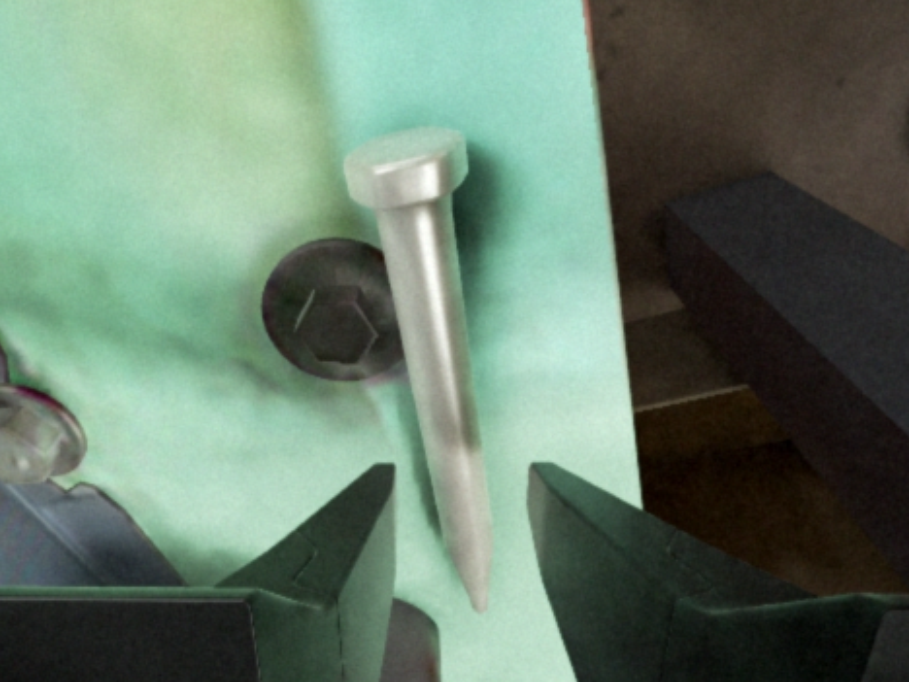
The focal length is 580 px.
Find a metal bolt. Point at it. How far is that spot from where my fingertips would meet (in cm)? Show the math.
Where the fingertips would meet: pixel (461, 488), depth ≈ 11.3 cm
Metal bolt: pixel (22, 424), depth ≈ 12.8 cm
Ahead = object depth - fingertip depth = 12.8 - 11.3 = 1.5 cm
Right of the fingertips ≈ -9.5 cm
Down from the fingertips ≈ -1.2 cm
Distance = √(ahead² + right² + down²) = √(1.5² + (-9.5)² + (-1.2)²) = 9.7 cm
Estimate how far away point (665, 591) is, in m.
0.061
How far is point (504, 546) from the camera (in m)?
0.155
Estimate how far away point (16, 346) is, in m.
0.126
